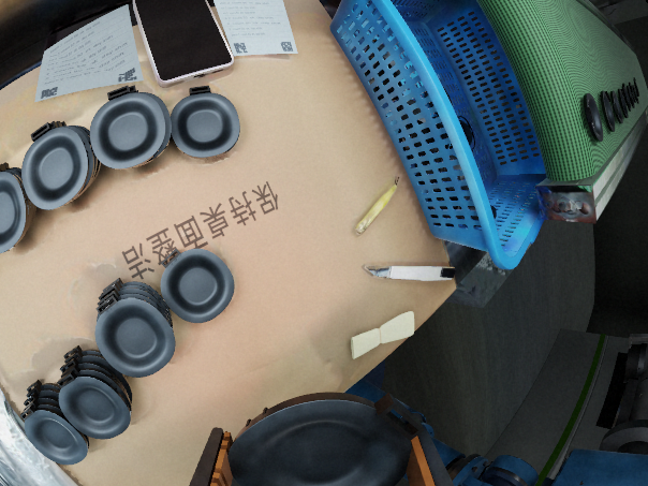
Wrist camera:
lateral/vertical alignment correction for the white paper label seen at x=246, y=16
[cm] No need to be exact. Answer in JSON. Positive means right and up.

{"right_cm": -7, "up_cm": 28}

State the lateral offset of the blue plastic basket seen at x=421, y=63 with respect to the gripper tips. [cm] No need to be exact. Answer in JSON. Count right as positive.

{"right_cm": 9}

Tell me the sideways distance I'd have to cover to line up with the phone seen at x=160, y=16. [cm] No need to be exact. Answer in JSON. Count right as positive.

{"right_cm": -15}

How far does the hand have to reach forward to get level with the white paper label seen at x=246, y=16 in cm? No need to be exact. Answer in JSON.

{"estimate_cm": 24}

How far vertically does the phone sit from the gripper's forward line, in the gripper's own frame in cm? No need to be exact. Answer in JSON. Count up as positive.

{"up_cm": 26}

